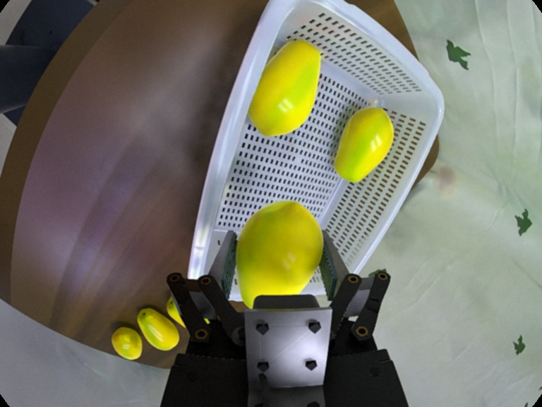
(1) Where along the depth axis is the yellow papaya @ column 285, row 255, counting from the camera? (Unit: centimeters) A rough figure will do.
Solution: Looks like 15 cm.
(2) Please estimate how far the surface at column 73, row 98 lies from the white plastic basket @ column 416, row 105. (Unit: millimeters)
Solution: It comes to 433 mm.
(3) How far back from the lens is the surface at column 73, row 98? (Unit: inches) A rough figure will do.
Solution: Its depth is about 7 in.
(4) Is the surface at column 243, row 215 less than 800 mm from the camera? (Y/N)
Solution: Y
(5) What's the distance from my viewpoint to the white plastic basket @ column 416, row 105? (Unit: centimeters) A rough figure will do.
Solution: 25 cm from the camera.
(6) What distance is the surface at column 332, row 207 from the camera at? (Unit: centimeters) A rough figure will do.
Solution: About 37 cm from the camera.
